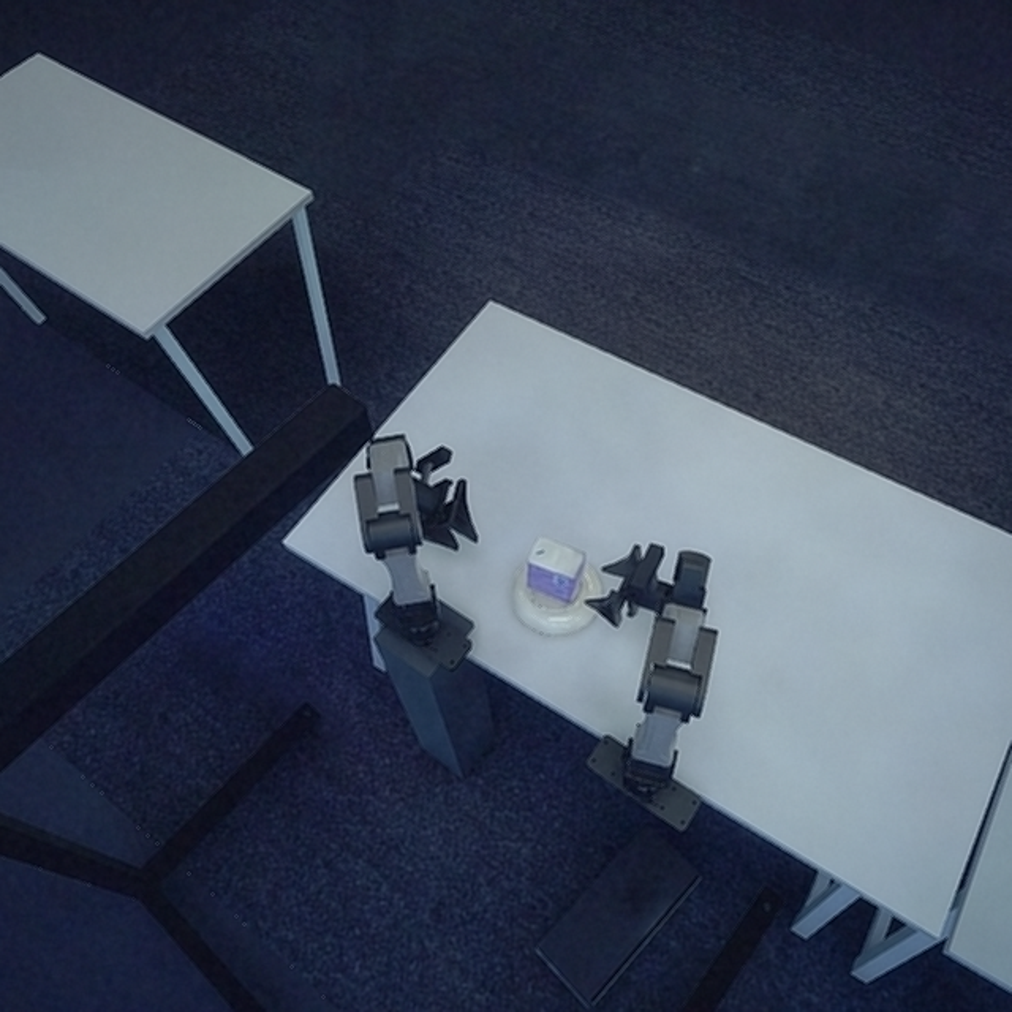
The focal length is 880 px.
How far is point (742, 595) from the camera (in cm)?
175.5
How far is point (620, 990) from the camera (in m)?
2.068
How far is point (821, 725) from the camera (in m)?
1.616
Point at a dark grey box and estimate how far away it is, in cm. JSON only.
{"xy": [650, 892], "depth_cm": 201.7}
